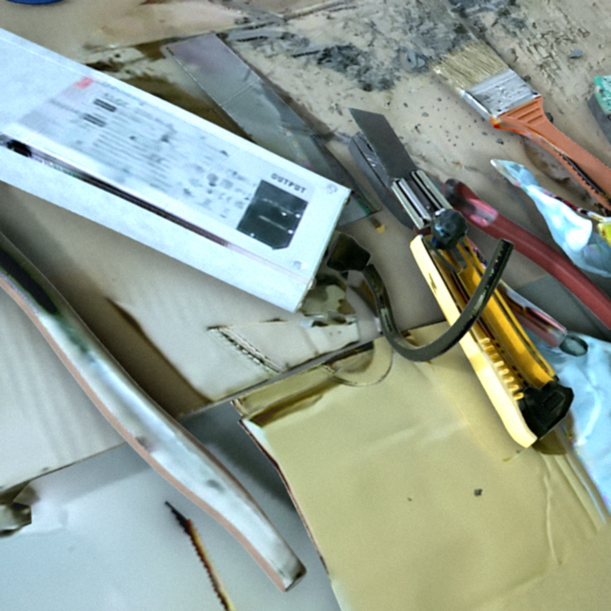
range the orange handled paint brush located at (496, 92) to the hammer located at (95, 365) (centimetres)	29
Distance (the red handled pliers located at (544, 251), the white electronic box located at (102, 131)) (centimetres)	23
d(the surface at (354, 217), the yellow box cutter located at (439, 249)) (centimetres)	6
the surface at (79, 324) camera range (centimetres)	36
